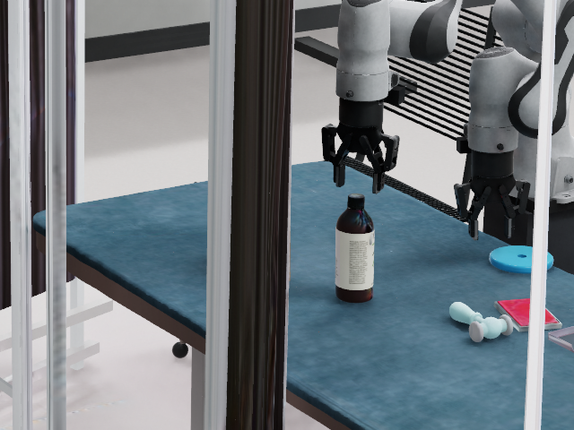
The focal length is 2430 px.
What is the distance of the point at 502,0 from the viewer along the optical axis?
15.346 ft

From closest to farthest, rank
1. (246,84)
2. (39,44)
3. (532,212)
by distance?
(246,84)
(532,212)
(39,44)

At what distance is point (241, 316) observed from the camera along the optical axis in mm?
3495

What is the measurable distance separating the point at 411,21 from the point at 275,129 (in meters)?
0.530

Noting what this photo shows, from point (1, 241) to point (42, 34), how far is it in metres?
0.464

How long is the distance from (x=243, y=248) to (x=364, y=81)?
663mm

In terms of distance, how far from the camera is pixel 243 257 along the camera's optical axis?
3470 millimetres

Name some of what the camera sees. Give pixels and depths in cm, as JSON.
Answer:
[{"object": "blue disc", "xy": [512, 262], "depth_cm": 436.9}, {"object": "toy hammer", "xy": [475, 319], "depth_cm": 408.1}, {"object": "dark bottle", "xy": [352, 287], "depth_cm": 417.9}]

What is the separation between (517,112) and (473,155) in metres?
0.174

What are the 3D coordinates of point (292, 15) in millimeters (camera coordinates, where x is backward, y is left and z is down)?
(-3638, -9, -299)

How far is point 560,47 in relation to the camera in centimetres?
413.7

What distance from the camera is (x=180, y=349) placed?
225.39 inches

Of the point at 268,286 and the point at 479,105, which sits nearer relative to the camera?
the point at 268,286

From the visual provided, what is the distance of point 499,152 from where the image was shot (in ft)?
14.039

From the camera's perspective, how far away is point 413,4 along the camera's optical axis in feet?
13.429

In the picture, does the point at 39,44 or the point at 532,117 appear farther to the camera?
the point at 39,44

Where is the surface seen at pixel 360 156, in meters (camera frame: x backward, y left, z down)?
(-5.797, -0.177, -0.140)

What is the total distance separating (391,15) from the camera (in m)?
4.083
